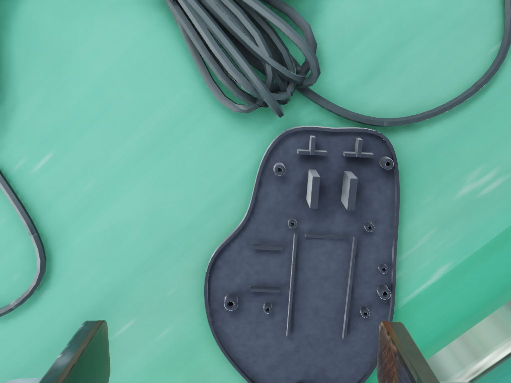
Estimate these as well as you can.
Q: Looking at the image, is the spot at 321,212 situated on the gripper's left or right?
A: Right
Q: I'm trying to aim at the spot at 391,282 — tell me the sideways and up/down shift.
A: 5.5cm to the right and 0.9cm up
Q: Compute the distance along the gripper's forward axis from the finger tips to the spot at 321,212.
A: 1.7cm
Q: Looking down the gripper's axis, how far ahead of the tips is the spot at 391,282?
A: 1.8cm
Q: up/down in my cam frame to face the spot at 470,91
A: Up
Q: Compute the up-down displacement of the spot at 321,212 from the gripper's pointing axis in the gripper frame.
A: 3.6cm up
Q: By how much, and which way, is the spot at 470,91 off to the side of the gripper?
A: 7.6cm to the right
